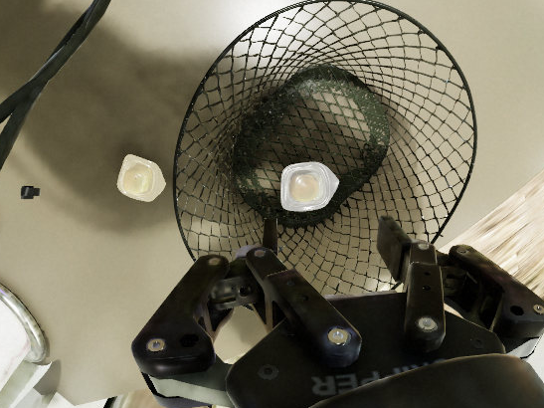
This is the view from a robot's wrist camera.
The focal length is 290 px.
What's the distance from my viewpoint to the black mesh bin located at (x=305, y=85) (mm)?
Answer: 233mm
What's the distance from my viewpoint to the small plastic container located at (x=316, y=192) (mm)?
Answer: 235mm
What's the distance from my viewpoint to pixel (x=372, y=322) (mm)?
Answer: 81mm
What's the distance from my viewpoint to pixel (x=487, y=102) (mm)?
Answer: 232mm
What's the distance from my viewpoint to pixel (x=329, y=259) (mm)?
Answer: 294mm
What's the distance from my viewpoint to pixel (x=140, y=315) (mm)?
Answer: 330mm
